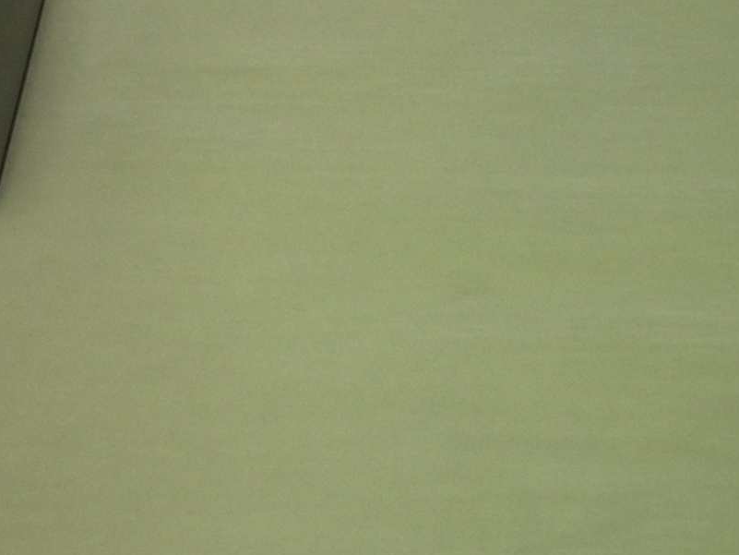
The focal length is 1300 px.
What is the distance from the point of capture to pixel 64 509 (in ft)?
1.33

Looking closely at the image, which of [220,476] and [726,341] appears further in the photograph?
[726,341]

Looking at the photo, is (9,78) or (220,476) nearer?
(220,476)

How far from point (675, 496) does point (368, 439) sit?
0.319 feet

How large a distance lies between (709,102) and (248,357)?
8.07 inches

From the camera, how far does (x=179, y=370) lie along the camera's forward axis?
0.43 metres

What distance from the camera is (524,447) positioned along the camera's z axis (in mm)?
418

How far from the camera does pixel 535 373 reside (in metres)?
0.43

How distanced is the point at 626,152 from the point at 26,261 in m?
0.22

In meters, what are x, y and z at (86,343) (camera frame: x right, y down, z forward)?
(-0.096, 0.022, 0.439)

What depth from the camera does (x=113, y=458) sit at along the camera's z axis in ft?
1.36

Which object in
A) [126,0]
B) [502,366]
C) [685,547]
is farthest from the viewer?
[126,0]

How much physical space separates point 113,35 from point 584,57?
0.19 meters

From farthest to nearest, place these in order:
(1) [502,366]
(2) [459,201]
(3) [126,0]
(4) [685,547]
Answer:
(3) [126,0] → (2) [459,201] → (1) [502,366] → (4) [685,547]

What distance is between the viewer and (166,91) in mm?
504

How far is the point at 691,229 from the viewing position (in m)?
0.47

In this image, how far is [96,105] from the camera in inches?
19.66

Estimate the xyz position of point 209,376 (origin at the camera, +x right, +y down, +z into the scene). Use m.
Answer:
(-0.053, 0.033, 0.432)

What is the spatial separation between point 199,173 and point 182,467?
12.0cm

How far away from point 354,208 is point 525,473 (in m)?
0.12

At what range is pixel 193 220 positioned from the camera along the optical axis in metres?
0.47

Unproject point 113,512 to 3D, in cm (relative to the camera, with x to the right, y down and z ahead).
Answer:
(-7.9, 7.3, 40.5)

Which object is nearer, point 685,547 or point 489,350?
point 685,547
